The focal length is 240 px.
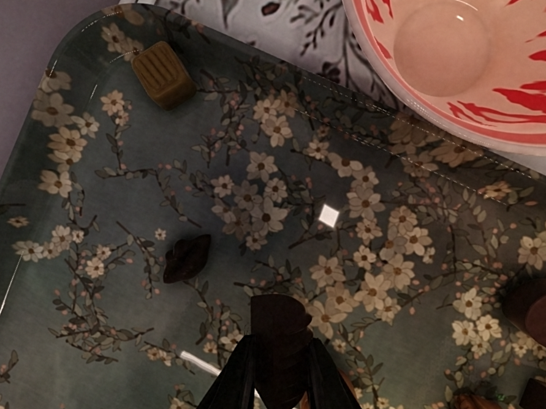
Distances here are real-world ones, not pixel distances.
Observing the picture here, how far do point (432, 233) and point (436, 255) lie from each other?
0.037 ft

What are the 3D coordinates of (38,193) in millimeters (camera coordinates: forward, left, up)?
(129, 125, 6)

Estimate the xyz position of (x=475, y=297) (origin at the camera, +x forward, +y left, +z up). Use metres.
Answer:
(0.122, -0.101, -0.047)

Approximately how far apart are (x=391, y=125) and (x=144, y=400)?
18.9cm

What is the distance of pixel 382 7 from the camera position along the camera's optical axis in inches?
4.24

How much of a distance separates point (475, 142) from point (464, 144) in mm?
47

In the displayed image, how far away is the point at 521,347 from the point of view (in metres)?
0.121

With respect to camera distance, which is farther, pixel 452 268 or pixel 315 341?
pixel 452 268

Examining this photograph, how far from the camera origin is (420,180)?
12.5 cm

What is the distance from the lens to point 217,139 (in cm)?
12.9

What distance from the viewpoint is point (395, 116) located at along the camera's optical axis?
111 millimetres

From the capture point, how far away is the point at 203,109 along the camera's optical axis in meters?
0.129

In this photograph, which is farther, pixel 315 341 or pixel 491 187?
pixel 491 187

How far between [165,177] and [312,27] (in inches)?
4.40

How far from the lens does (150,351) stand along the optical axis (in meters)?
0.128

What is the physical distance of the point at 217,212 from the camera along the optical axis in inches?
5.05

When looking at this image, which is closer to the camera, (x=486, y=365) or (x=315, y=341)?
(x=315, y=341)
